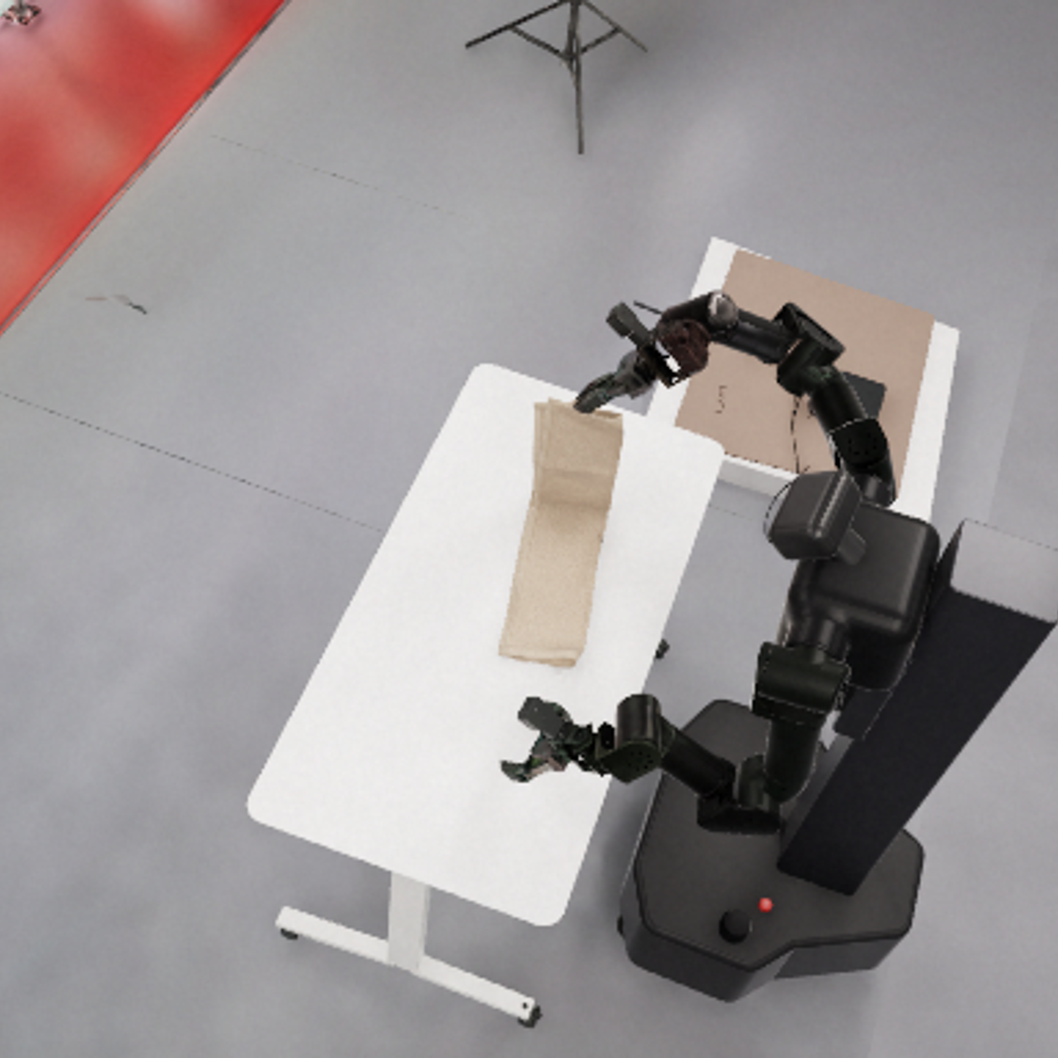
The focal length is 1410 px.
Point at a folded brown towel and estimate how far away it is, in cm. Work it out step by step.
Pixel: (533, 610)
Edge pixels: (544, 663), (579, 413)
Size in the image = sqrt((579 - 544)**2 + (663 - 413)**2) = 252 px
Actual size ~ 49.4 cm
Depth = focal length * actual size / size in the image = 1410 * 49.4 / 252 = 276.4 cm
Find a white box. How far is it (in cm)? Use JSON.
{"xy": [921, 497], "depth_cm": 405.7}
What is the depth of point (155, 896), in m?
3.199
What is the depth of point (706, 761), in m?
2.386
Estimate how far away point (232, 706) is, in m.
3.497
